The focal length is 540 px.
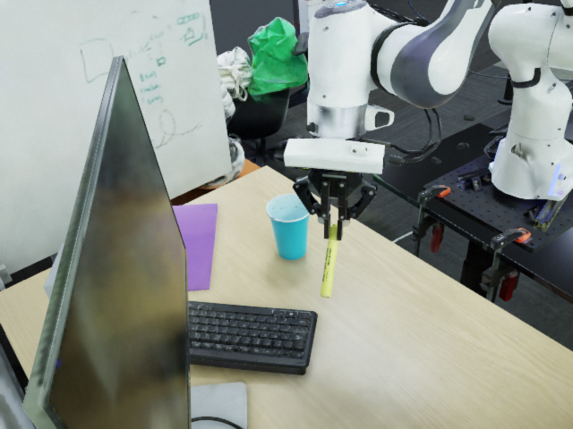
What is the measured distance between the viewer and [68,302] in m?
0.342

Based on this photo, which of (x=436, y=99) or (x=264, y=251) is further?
(x=264, y=251)

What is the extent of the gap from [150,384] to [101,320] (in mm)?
133

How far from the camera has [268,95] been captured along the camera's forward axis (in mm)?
2513

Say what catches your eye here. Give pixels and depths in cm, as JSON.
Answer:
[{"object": "yellow highlighter", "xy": [332, 251], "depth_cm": 86.6}, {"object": "blue cup", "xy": [289, 210], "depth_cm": 114.1}, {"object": "green bag", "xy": [270, 75], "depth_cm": 240.7}, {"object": "black keyboard", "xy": [287, 340], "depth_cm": 92.9}]

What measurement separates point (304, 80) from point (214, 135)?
3.619 feet

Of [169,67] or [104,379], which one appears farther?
[169,67]

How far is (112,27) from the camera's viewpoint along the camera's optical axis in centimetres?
120.4

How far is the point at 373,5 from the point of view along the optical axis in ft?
2.613

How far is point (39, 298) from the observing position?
1090 mm

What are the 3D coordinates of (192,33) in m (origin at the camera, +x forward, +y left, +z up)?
(1.348, 0.235, 0.456)

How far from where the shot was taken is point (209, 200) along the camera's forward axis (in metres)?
1.332

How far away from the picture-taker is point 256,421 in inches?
32.97

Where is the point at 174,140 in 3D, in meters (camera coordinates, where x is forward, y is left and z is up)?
(1.449, 0.304, 0.200)

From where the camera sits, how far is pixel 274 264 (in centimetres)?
112.6

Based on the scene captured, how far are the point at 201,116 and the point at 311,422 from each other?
91.8cm

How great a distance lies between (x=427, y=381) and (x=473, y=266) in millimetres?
501

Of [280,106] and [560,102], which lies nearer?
[560,102]
